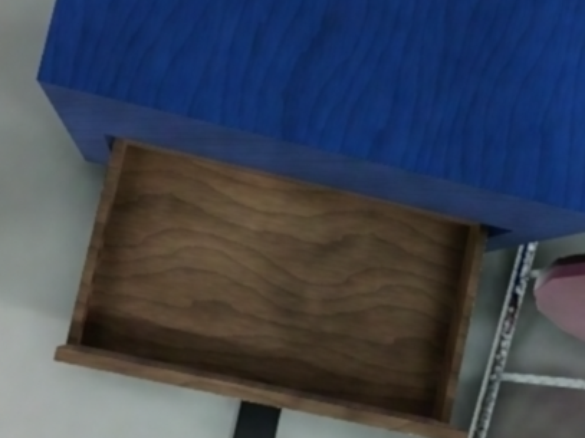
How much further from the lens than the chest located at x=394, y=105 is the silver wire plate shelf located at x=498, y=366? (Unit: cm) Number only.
11.0
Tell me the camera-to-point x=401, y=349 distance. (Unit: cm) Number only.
30.7
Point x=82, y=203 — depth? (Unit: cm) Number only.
33.3
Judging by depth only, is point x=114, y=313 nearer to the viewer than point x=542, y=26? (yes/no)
no
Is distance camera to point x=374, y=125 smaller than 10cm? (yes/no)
no
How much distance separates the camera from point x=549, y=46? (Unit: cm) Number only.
23.4
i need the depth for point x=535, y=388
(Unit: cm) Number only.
34.5
